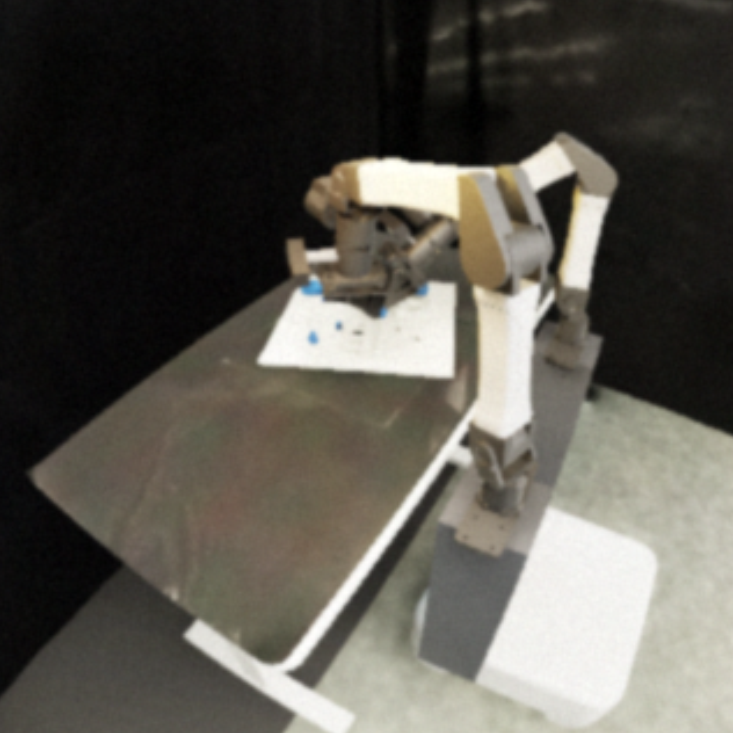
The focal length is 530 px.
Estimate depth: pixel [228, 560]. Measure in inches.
26.5
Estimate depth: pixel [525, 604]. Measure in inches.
44.4
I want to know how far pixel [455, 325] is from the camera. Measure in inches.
45.1
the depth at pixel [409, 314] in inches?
45.6
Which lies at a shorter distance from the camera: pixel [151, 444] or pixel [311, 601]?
pixel [311, 601]
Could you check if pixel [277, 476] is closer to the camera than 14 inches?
nope
